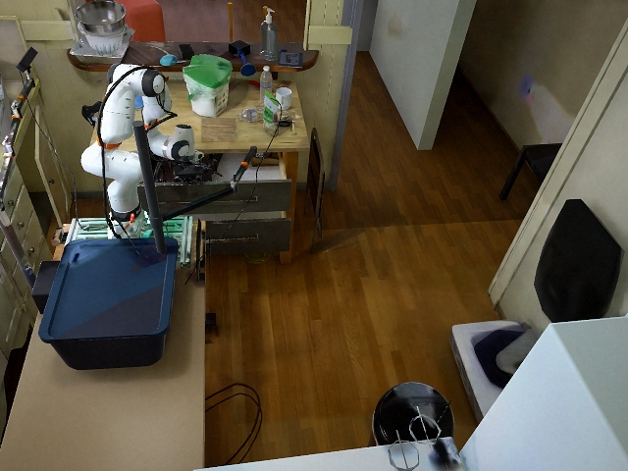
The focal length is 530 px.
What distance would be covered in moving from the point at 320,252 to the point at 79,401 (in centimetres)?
187.6

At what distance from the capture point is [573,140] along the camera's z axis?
2371 millimetres

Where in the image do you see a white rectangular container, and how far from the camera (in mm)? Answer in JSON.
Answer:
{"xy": [475, 331], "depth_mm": 2861}

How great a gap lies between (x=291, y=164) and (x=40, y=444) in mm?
1661

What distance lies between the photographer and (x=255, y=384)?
2.676m

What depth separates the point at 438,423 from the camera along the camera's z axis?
1948 millimetres

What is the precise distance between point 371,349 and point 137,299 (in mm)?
1472

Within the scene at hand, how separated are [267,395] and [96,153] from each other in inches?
56.31

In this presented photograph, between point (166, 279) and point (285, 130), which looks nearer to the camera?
point (166, 279)

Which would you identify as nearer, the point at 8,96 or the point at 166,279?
the point at 166,279

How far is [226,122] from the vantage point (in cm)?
271.2

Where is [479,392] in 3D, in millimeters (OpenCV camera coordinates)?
(823, 784, 2614)

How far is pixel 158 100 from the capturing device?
207.8 centimetres

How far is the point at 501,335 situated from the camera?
111.16 inches

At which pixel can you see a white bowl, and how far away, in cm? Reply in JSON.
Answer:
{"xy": [100, 44], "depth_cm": 268.1}

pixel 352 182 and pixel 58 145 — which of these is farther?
pixel 352 182

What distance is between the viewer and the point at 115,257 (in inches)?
76.02

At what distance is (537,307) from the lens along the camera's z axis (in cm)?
274.6

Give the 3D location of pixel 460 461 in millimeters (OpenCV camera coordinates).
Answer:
(423, 652, 1513)

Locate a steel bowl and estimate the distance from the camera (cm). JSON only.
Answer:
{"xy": [89, 16], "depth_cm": 272.4}
